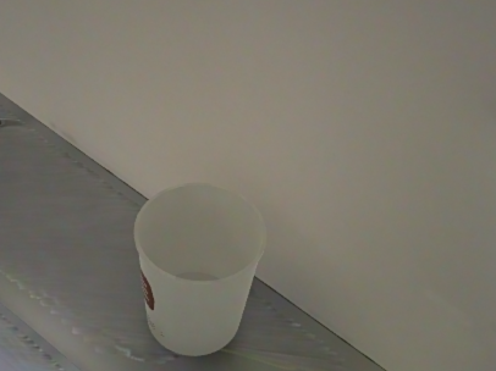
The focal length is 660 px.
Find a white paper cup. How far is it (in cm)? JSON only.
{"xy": [205, 286], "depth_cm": 33.1}
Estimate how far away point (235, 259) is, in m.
0.405
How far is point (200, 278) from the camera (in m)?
0.424
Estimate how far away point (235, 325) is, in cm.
38.6
